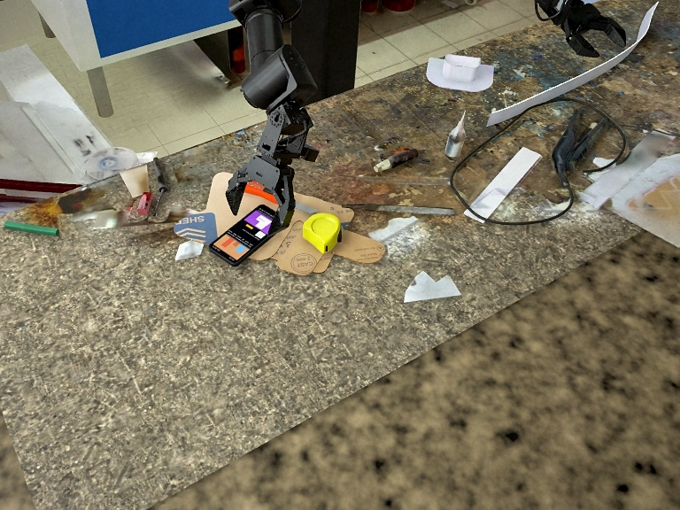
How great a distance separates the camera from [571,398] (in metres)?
1.16

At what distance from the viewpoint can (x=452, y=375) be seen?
117.9cm

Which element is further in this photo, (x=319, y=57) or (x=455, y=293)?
(x=319, y=57)

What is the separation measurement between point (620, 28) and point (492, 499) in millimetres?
1276

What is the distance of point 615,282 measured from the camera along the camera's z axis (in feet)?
4.42

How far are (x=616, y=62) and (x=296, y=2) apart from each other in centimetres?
98.9

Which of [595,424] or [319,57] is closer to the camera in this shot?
[595,424]

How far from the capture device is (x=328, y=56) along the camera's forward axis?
6.743 feet

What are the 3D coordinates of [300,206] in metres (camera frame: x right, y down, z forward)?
(-0.087, -0.106, 1.417)

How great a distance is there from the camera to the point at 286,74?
1229 millimetres

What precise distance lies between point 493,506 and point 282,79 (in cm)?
83.4

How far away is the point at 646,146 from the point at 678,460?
2.743ft

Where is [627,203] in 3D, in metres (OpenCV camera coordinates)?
(0.644, -0.117, 1.492)

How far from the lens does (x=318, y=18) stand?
1.98m

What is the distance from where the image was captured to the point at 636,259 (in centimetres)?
139.1

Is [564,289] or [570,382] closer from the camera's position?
[570,382]

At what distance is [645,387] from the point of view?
1.19 meters
